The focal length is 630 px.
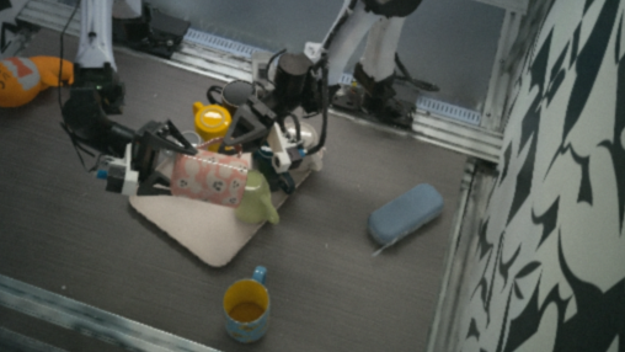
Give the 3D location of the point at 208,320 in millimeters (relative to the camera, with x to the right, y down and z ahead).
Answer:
(-203, 282, 1232)

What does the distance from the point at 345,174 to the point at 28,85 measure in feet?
2.409

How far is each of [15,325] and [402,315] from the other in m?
0.749

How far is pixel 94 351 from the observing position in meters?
1.188

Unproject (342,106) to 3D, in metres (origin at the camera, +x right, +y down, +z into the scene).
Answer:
(0.072, -0.165, 1.503)

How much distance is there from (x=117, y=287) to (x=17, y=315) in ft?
0.620

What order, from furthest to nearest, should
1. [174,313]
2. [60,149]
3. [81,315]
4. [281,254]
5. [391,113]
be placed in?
[391,113] > [60,149] > [281,254] > [174,313] > [81,315]

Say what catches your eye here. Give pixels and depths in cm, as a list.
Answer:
- pink mug (195, 182): 104.9 cm
- light blue pencil case (428, 200): 136.0 cm
- blue mug (250, 312): 123.6 cm

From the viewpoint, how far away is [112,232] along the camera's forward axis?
131.6cm

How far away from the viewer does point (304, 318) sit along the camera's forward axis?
124.7 centimetres

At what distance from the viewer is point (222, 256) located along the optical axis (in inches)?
51.13

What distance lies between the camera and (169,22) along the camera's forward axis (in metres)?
1.617

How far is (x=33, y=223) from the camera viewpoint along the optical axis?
1313mm

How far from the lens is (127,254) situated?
1293 millimetres

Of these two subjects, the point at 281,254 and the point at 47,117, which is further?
the point at 47,117

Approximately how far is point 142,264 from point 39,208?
0.258 m

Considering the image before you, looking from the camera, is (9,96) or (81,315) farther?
(9,96)

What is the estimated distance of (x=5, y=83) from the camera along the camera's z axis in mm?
1383
